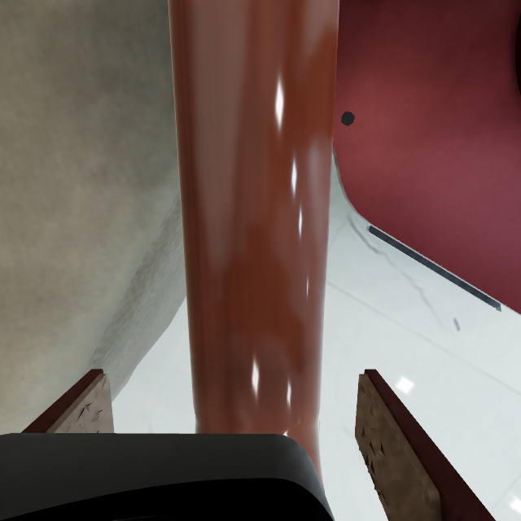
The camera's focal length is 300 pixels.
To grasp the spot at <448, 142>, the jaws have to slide right.
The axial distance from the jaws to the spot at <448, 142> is 23.8 cm.
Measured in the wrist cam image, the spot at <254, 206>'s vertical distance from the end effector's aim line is 6.0 cm up.
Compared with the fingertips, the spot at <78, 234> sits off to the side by 8.8 cm to the left.
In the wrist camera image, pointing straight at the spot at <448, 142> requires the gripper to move up.
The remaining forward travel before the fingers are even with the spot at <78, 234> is 7.5 cm.
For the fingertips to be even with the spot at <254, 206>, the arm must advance 1.3 cm.
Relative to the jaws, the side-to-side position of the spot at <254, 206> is 0.6 cm to the right.
